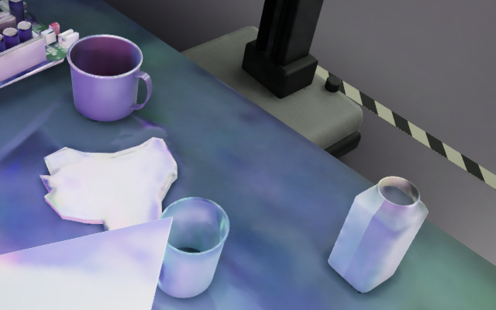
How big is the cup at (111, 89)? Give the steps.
Physical size ≈ 10.1 cm
Opposite edges: (103, 34), (117, 120)
Apparent size = √((117 - 103)² + (120 - 34)²) = 87 px
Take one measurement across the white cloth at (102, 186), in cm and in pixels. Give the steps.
Physical size ≈ 13.2 cm
Opposite edges: (47, 193), (175, 179)
Apparent size = √((175 - 47)² + (193 - 179)²) = 129 px
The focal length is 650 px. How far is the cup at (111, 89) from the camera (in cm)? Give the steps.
Distance from the camera = focal length × physical size / apparent size = 650 × 10.1 / 87 = 75.5 cm
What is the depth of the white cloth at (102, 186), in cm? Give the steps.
Distance from the camera = focal length × physical size / apparent size = 650 × 13.2 / 129 = 66.5 cm
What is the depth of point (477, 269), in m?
0.693
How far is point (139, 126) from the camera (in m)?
0.760
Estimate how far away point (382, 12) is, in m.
2.483
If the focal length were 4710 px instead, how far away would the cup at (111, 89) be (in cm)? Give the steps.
Distance from the camera = focal length × physical size / apparent size = 4710 × 10.1 / 87 = 546.8 cm
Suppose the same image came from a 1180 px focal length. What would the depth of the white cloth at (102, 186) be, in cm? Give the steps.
Distance from the camera = focal length × physical size / apparent size = 1180 × 13.2 / 129 = 120.7 cm
